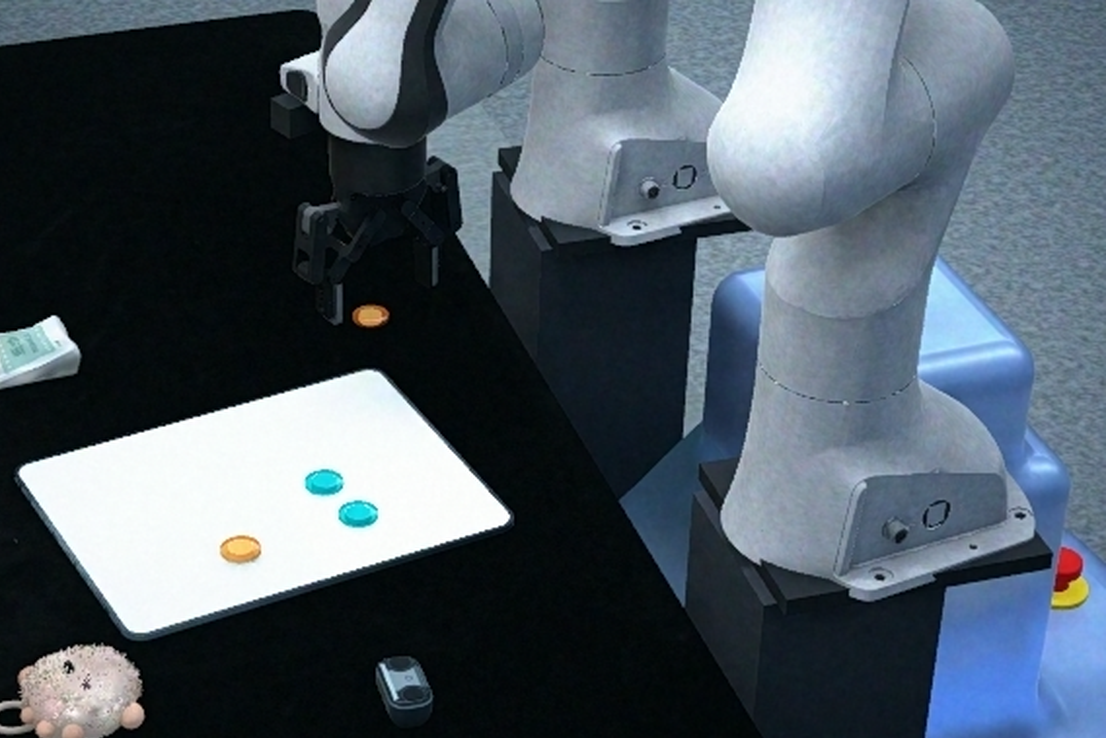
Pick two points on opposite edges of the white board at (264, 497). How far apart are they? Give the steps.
True size ≈ 30.1 cm
Edges: (68, 557), (447, 442)
Size in pixels = √((447 − 68)² + (557 − 442)²) = 396 px
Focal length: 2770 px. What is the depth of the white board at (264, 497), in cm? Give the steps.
Distance = focal length × true size ÷ size in pixels = 2770 × 30.1 ÷ 396 = 210.5 cm
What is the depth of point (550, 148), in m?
2.321
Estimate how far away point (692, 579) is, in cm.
206.9
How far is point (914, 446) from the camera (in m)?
1.910
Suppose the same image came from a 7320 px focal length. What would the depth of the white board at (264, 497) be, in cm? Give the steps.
Distance = focal length × true size ÷ size in pixels = 7320 × 30.1 ÷ 396 = 556.4 cm
